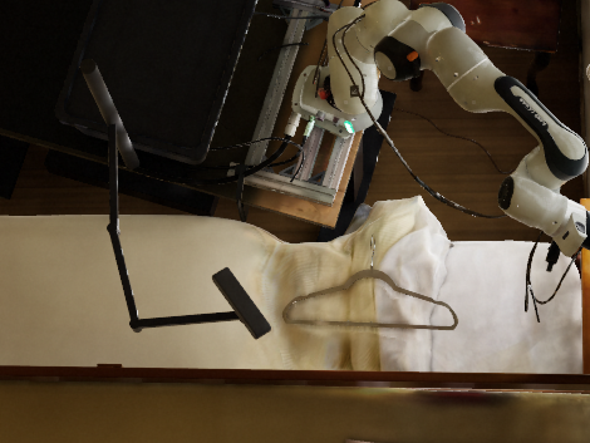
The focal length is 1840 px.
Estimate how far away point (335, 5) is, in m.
4.68
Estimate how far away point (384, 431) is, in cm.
352.5
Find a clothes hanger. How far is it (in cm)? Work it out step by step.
Location: (382, 274)
Opposite edges: (369, 326), (372, 258)
Apparent span = √((372 − 369)² + (326 − 258)²) = 68 px
Actual span ≈ 16.6 cm
Distance = focal length × actual span / apparent span = 1840 × 16.6 / 68 = 449.2 cm
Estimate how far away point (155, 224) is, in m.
4.59
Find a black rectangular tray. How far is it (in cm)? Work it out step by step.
Location: (182, 50)
Opposite edges: (85, 22), (234, 71)
Apparent span = √((234 − 85)² + (71 − 22)²) = 157 px
Actual span ≈ 39.2 cm
Distance = focal length × actual span / apparent span = 1840 × 39.2 / 157 = 459.4 cm
